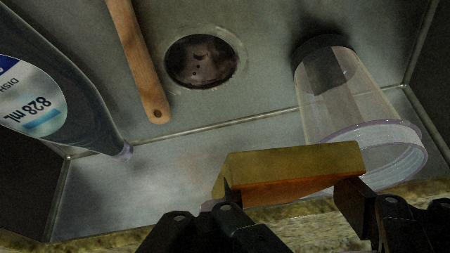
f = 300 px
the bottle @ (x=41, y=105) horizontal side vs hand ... left
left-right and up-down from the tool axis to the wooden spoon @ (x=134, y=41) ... 12 cm to the left and 8 cm up
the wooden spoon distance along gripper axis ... 15 cm
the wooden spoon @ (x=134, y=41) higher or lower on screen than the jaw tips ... higher
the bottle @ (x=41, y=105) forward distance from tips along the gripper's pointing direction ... 15 cm
